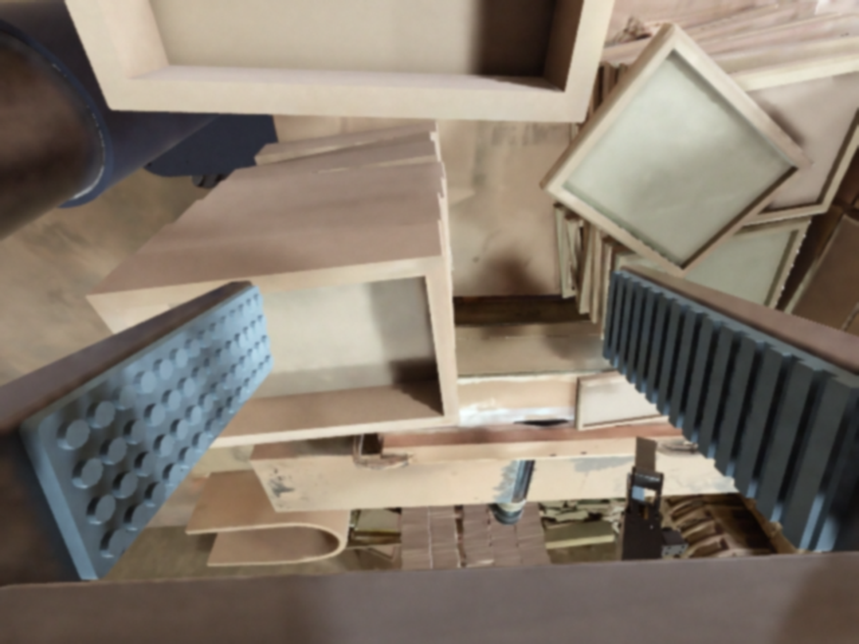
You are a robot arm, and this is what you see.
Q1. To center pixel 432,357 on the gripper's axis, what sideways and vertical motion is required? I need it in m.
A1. Go 0.002 m to the right and 0.082 m down.

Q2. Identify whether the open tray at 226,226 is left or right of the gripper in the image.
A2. I'm going with left.

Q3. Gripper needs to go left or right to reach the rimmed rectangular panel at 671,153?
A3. Right.

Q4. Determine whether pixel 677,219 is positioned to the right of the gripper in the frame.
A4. yes

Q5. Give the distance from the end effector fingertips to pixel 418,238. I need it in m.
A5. 0.105 m from the fingertips.

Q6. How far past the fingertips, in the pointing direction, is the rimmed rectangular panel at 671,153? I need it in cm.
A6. 24.5 cm or so.

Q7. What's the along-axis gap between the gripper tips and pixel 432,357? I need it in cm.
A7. That'd be 15.0 cm.

